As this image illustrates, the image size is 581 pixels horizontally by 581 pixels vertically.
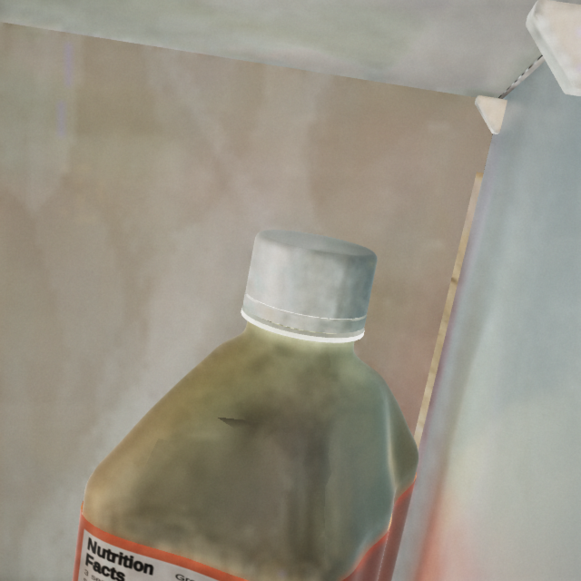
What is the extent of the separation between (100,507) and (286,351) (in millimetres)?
56

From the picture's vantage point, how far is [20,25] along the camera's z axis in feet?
1.087

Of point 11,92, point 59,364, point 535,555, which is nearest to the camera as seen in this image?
point 535,555

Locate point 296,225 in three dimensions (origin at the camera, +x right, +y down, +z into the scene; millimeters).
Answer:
(3, -31, 322)

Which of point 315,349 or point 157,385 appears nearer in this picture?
point 315,349

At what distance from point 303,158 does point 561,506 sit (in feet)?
0.829

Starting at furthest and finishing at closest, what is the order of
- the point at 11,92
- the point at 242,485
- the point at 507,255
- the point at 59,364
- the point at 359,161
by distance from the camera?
the point at 59,364, the point at 11,92, the point at 359,161, the point at 507,255, the point at 242,485

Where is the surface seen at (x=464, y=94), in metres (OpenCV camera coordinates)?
(0.075, -0.085, 0.292)

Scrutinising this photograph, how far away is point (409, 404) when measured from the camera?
0.326 m

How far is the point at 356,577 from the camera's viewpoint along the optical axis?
0.161 metres

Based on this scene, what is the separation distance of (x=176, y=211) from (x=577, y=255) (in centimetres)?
25.7

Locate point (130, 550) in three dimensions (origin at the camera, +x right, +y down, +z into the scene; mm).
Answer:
(-36, 59, 153)

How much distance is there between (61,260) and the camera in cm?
35.0

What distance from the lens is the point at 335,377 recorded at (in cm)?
16.7

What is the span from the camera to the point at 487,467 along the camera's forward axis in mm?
132

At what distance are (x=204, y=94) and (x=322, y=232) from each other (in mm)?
86

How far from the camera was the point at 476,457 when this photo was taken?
0.490 ft

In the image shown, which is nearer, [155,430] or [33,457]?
[155,430]

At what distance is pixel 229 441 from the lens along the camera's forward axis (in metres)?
0.153

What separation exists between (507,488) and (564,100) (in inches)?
3.10

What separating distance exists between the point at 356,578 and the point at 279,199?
0.197m

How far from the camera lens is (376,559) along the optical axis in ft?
0.567

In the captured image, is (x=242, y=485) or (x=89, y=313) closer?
(x=242, y=485)
